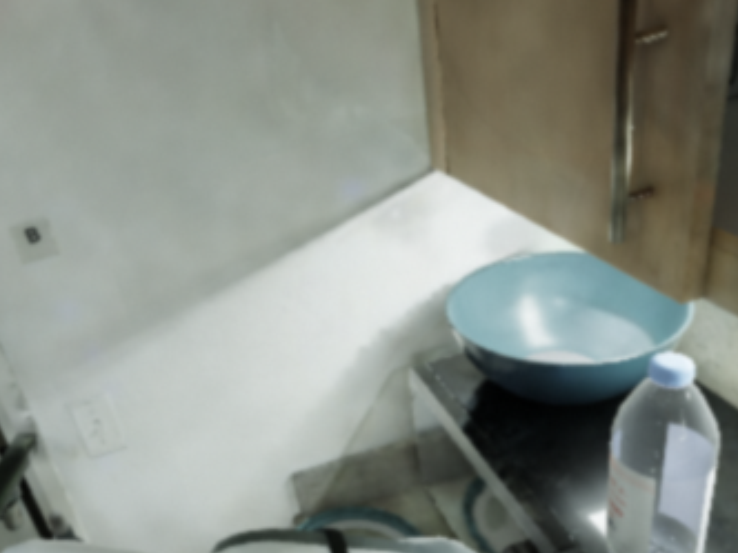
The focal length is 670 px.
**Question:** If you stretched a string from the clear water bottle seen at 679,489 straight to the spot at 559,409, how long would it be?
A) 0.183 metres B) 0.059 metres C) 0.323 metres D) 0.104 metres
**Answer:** C) 0.323 metres

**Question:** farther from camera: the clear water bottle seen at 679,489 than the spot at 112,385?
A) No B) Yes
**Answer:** A) No

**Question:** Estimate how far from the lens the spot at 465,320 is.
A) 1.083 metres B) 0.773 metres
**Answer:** A) 1.083 metres

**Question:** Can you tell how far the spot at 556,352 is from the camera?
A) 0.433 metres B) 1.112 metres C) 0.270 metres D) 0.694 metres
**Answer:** B) 1.112 metres

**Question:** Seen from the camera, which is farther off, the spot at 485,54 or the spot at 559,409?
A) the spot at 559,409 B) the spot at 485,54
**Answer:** A) the spot at 559,409

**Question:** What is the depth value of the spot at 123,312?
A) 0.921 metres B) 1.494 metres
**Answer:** A) 0.921 metres

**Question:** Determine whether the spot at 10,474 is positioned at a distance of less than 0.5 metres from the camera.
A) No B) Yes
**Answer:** A) No

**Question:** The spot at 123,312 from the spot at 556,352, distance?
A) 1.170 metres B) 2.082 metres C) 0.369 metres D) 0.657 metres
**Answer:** D) 0.657 metres

